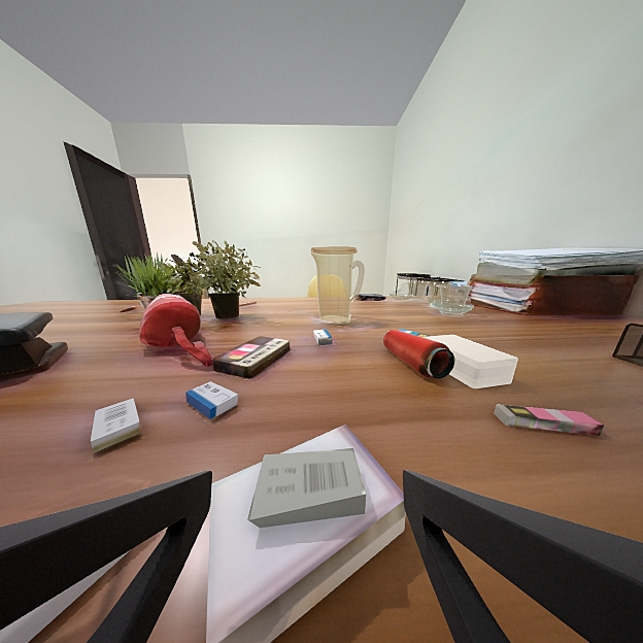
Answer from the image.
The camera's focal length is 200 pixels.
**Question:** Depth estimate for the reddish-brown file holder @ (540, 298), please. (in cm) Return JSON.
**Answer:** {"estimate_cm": 62.4}

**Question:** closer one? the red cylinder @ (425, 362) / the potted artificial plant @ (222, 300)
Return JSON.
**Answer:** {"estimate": "red cylinder"}

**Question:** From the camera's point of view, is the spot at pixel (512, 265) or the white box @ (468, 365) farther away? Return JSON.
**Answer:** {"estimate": "spot at pixel (512, 265)"}

